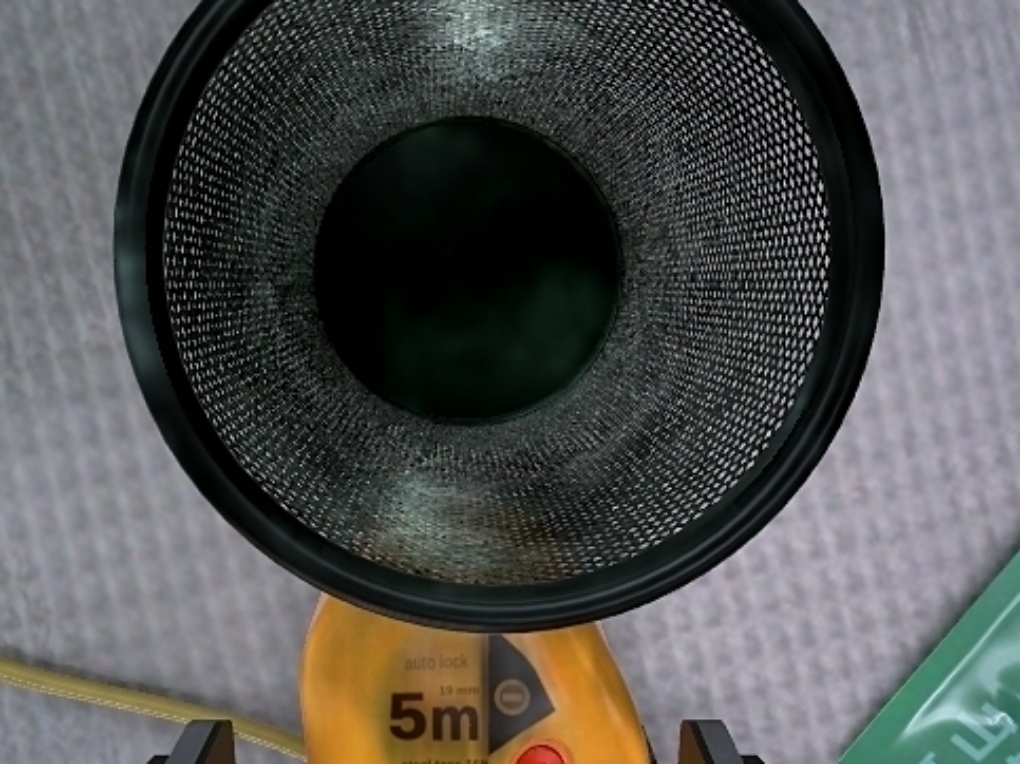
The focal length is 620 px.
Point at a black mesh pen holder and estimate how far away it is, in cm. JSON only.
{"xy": [493, 222], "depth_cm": 15.8}
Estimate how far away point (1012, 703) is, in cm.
16.1
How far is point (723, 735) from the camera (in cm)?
11.1
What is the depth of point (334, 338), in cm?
15.8
